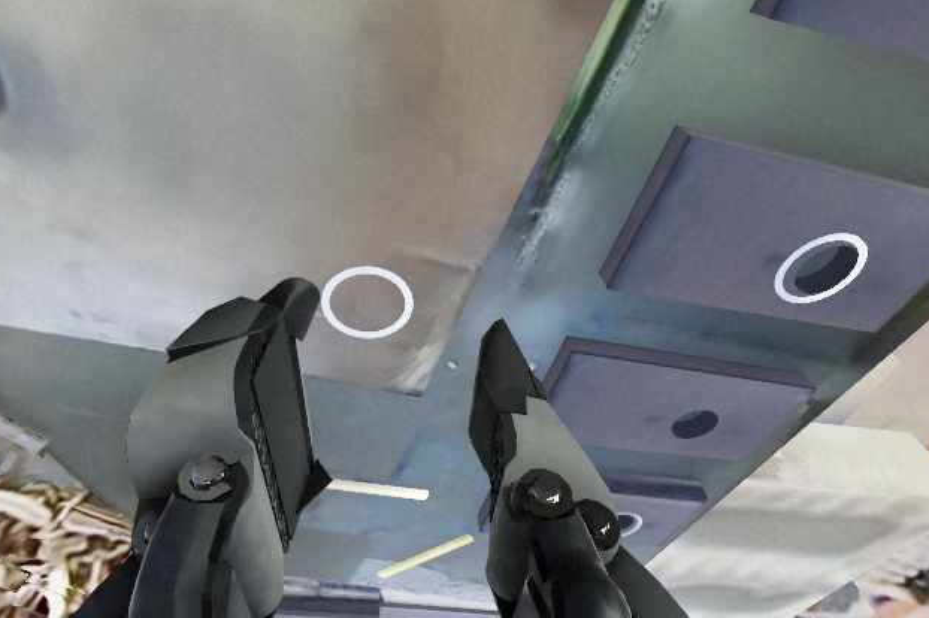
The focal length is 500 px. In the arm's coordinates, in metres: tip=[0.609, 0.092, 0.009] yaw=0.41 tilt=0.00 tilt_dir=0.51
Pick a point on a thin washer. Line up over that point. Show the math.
Thin washer: at (395, 278)
Going straight down, the gripper lands at: (397, 301)
Gap right in the picture ≈ -0.001 m
Gap up in the picture ≈ 0.010 m
Picture right, in the arm's axes = (cos(yaw), sin(yaw)) = (cos(0.41), sin(0.41)) = (0.917, 0.399)
Picture up, in the arm's axes = (-sin(yaw), cos(yaw)) = (-0.399, 0.917)
Move = gap right · picture right + gap up · picture up = -0.001 · (0.917, 0.399) + 0.010 · (-0.399, 0.917) = (-0.005, 0.009) m
New position = tip + move = (0.609, 0.092) + (-0.005, 0.009) = (0.604, 0.101) m
Distance to move = √((-0.005)² + 0.009²) = 0.010 m
Lined up before the move (within 0.02 m)? 0.010 < 0.02, so yes
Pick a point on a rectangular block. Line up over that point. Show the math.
Rectangular block: at (680, 221)
Going straight down, the gripper lands at: (397, 301)
Gap right in the picture ≈ 0.082 m
Gap up in the picture ≈ 0.021 m
Picture right, in the arm's axes = (cos(yaw), sin(yaw)) = (cos(0.41), sin(0.41)) = (0.917, 0.399)
Picture up, in the arm's axes = (-sin(yaw), cos(yaw)) = (-0.399, 0.917)
Move = gap right · picture right + gap up · picture up = 0.082 · (0.917, 0.399) + 0.021 · (-0.399, 0.917) = (0.067, 0.052) m
New position = tip + move = (0.609, 0.092) + (0.067, 0.052) = (0.676, 0.144) m
Distance to move = √(0.067² + 0.052²) = 0.085 m
Lined up before the move (within 0.02 m)? 0.085 ≥ 0.02, so no
